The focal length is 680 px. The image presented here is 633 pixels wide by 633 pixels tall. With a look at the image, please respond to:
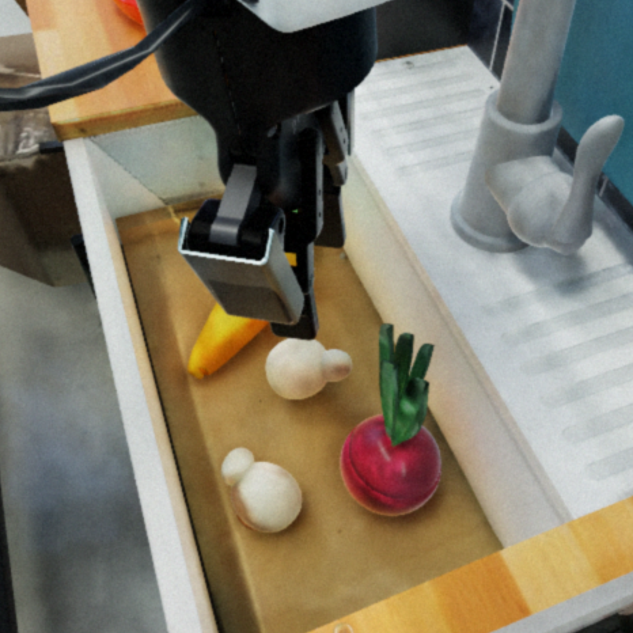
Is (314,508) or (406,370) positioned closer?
(406,370)

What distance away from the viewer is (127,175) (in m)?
0.468

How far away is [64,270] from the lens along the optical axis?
3.429ft

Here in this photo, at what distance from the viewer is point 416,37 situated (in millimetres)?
457

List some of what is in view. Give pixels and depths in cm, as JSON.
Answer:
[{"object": "red radish", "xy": [397, 450], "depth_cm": 33.3}, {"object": "grey faucet", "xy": [539, 74], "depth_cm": 28.1}]

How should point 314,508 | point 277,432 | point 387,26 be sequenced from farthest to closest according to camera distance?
point 387,26 > point 277,432 > point 314,508

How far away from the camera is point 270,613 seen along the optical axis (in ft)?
1.091

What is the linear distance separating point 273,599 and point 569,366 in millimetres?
183

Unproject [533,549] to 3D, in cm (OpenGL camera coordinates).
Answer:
(8.4, -9.0, -25.6)

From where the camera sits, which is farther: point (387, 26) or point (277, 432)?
point (387, 26)

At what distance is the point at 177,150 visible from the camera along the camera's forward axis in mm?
465

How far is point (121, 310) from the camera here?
351 mm

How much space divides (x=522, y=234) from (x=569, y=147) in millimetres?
119

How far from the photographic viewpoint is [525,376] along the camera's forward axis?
306 mm

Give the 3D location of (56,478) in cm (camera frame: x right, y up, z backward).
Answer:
(-32.1, -20.3, -87.5)

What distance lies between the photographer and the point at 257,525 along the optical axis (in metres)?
0.345

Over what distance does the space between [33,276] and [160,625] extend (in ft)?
1.858

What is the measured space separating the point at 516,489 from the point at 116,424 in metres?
0.706
